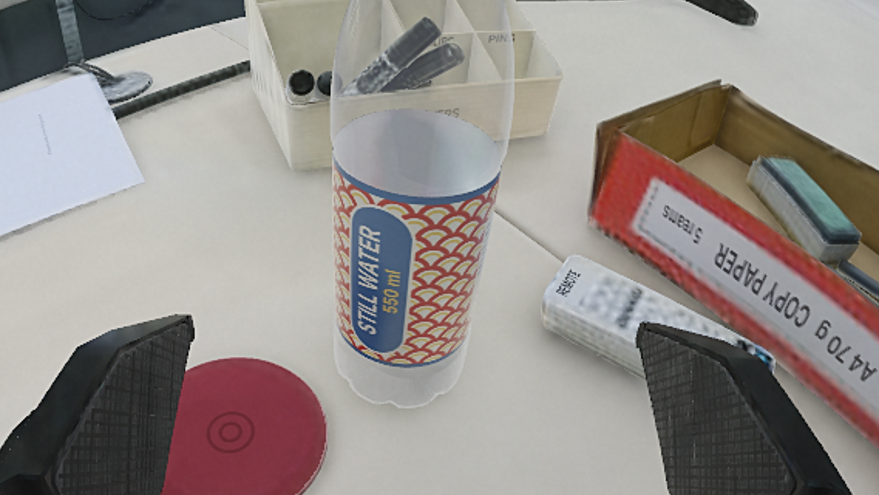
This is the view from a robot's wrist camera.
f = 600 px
- Which way, and how far, should the hand shift sideways to be centered on the green whiteboard eraser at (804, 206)?
- 0.315 meters to the right
- how far ahead of the gripper tips is the clear water bottle at (419, 45) along its axis
- Approximately 0.085 meters
- Can you tell which is nearer the fingertips, pixel (461, 249) or pixel (841, 269)?
- Pixel (461, 249)
- Where does pixel (436, 319) sit laterally compared with the fingertips?
- 0.013 meters to the right
- fingertips to the green whiteboard eraser, forward component along the gripper's pointing direction only?
- Approximately 0.277 meters
- Along the gripper's axis, how far is pixel (436, 319) ahead of the jaws?
- Approximately 0.109 meters
